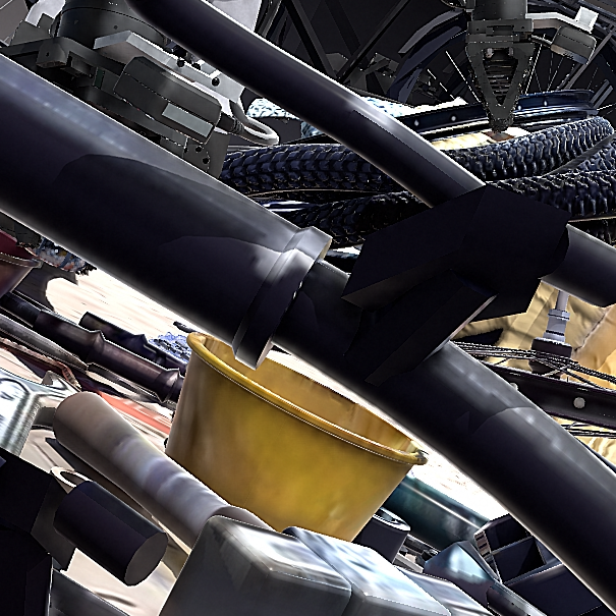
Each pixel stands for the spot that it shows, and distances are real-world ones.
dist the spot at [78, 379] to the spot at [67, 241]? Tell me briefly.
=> Around 458 mm.
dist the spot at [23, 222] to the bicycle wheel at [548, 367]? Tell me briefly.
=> Around 938 mm.
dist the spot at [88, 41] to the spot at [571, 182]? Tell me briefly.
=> Around 970 mm.
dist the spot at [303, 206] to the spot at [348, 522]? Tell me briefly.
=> Around 1664 mm.
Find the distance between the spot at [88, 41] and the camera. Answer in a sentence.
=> The spot at [88, 41] sits about 727 mm away.
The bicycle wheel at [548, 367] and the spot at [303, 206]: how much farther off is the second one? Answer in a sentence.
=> The spot at [303, 206] is 1023 mm farther back.
